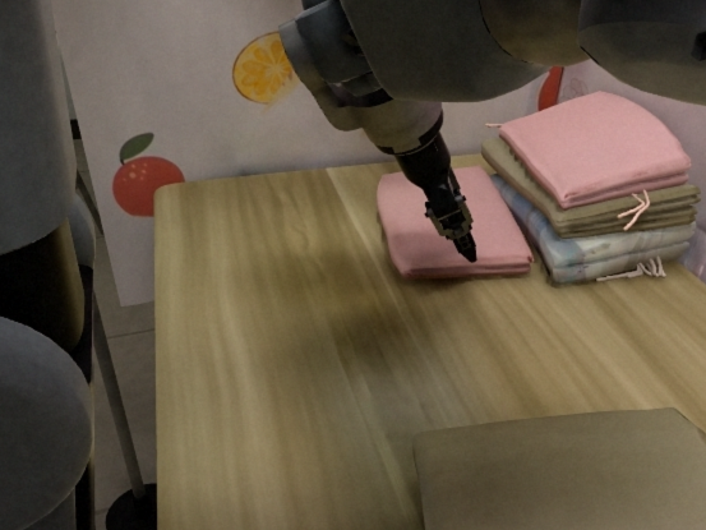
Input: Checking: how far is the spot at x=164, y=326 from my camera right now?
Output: 0.710 meters
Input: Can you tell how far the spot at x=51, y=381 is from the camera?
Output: 0.365 meters
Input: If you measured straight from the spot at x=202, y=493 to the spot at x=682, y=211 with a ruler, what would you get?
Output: 0.577 meters
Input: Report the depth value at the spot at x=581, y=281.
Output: 0.770 meters
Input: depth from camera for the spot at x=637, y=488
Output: 0.412 meters
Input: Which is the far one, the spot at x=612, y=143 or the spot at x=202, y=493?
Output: the spot at x=612, y=143
